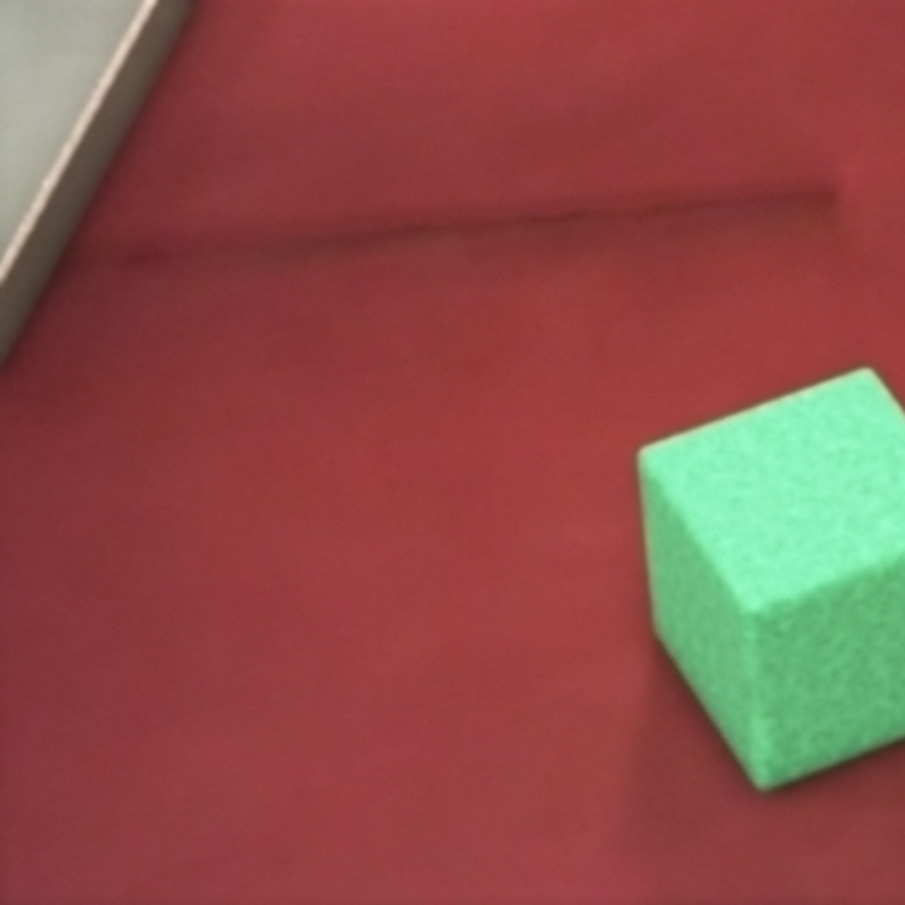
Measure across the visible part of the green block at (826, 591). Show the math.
Real size ≈ 7.8 cm
Edges: (755, 408), (885, 743)
Apparent size = √((885 − 755)² + (743 − 408)²) = 359 px
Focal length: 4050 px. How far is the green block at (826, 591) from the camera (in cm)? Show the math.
Distance = focal length × real size / apparent size = 4050 × 7.8 / 359 = 88.0 cm
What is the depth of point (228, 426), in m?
0.975
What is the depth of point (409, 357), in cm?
99.0
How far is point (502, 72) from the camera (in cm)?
107.0
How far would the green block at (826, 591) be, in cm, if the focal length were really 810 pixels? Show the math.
Distance = focal length × real size / apparent size = 810 × 7.8 / 359 = 17.6 cm
